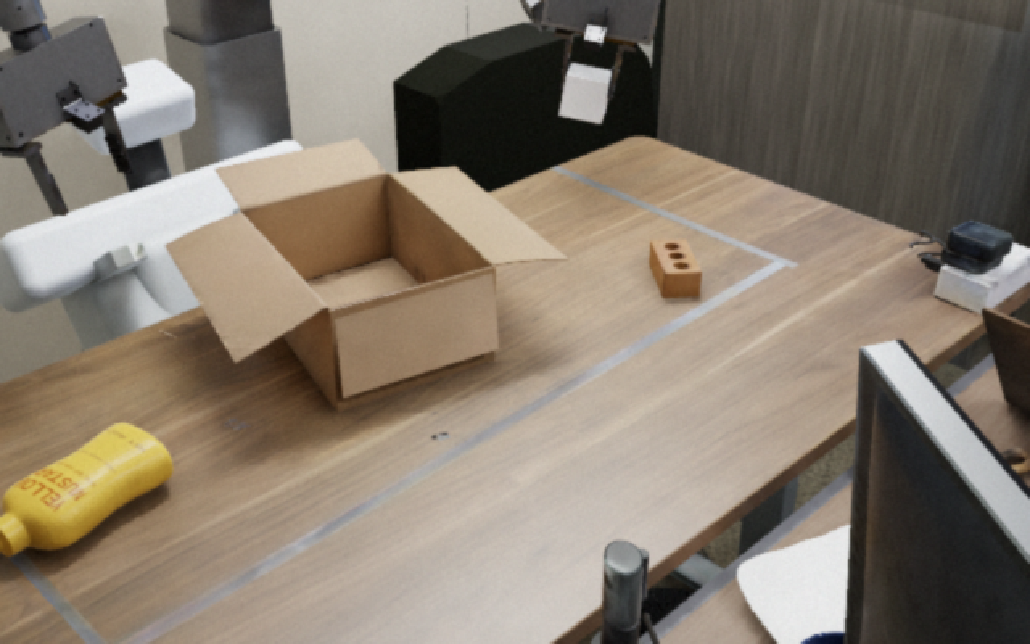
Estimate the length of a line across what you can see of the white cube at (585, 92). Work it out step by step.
Actual span ≈ 8.6 cm
Endpoints: (580, 120), (591, 66)
Apparent span = √((591 - 580)² + (120 - 66)²) = 55 px
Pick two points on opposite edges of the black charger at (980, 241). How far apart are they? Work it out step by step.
Actual span ≈ 8.0 cm
Endpoints: (948, 231), (1010, 252)
Apparent span = √((1010 - 948)² + (252 - 231)²) = 65 px
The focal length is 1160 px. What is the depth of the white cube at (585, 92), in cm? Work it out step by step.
Distance from the camera = focal length × actual span / apparent span = 1160 × 8.6 / 55 = 181.4 cm
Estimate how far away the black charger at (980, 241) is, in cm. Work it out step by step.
Distance from the camera = focal length × actual span / apparent span = 1160 × 8.0 / 65 = 142.8 cm
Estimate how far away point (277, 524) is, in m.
1.152
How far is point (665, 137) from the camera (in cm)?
342.2
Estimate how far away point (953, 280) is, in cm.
151.0
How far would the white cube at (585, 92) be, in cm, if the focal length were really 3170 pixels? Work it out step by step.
Distance from the camera = focal length × actual span / apparent span = 3170 × 8.6 / 55 = 495.7 cm
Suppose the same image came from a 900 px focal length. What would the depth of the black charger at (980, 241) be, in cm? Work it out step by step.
Distance from the camera = focal length × actual span / apparent span = 900 × 8.0 / 65 = 110.8 cm
